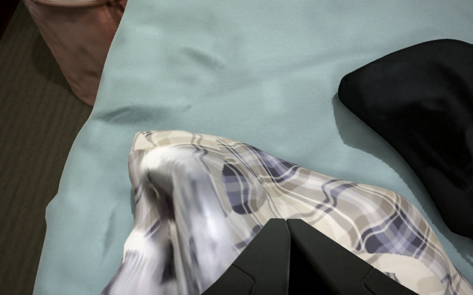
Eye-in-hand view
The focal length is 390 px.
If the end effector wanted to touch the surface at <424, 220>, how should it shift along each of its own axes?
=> 0.120 m right; 0.077 m down; 0.166 m forward
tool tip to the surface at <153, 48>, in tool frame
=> 0.108 m left; 0.040 m up; 0.320 m forward
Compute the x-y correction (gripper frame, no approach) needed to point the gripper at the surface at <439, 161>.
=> 0.137 m right; 0.040 m down
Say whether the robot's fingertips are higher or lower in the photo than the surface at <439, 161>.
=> Lower
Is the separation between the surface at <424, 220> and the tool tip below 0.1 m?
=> No
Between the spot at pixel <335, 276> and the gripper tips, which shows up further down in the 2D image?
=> The spot at pixel <335, 276>
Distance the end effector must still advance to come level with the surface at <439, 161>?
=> 0.191 m
